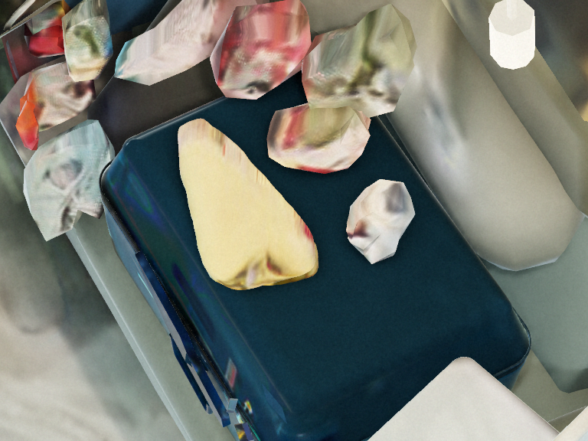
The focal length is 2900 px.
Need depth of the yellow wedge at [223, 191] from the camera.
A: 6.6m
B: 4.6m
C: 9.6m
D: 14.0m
B

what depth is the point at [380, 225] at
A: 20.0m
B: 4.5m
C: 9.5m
B

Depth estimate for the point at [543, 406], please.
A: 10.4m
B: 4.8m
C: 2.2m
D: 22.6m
B

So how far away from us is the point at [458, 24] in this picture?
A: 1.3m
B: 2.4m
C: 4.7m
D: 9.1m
C

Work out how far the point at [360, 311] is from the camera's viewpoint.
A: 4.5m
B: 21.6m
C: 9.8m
A

